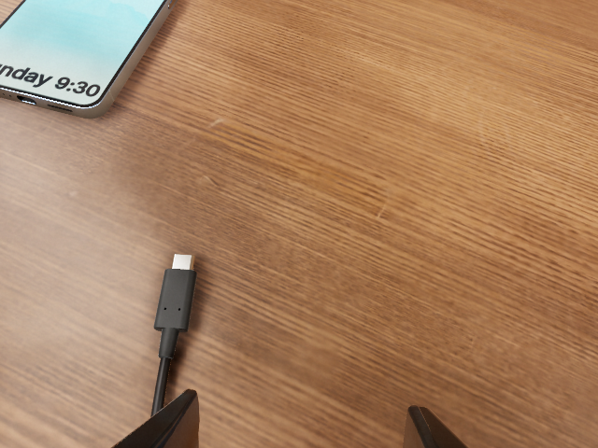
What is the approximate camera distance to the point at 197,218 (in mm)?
177

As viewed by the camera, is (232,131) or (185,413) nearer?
(185,413)

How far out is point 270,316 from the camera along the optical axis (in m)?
0.159

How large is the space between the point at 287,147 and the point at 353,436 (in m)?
0.122

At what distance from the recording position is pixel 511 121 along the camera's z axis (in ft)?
0.702

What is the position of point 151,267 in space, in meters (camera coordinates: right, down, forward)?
(-0.057, 0.017, 0.166)

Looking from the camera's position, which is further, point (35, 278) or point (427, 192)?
point (427, 192)

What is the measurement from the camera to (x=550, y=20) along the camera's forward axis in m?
0.255

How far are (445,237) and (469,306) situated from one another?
1.19 inches

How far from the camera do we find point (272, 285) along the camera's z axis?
165 mm

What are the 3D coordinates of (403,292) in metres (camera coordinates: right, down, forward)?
(0.041, 0.027, 0.167)

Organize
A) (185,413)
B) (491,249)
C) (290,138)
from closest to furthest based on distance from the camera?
(185,413) → (491,249) → (290,138)

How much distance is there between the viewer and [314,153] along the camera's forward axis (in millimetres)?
197

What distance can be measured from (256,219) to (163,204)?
4.0 centimetres

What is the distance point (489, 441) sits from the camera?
0.471ft

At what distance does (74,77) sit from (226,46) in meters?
0.077

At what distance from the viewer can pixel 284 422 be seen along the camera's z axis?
143 millimetres

